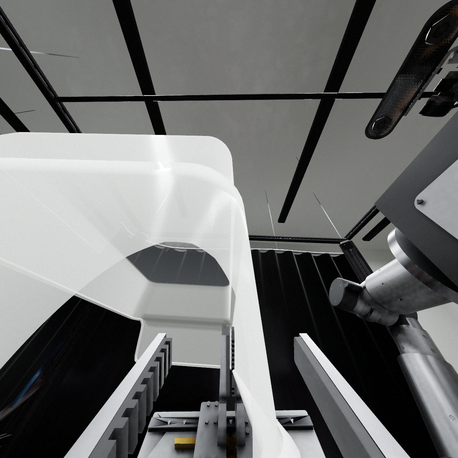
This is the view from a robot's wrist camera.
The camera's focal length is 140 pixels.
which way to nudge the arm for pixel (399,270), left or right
right

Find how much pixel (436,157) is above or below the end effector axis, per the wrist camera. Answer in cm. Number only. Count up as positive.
+14.4

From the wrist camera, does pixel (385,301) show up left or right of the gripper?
right

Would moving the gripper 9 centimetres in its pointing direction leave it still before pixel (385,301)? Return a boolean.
True

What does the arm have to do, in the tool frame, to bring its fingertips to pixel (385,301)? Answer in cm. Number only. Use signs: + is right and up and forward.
[+30.2, -7.7, +21.1]

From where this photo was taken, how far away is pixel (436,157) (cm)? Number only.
17.1

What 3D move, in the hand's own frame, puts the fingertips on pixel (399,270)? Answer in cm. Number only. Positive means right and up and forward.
[+29.5, -1.1, +18.2]

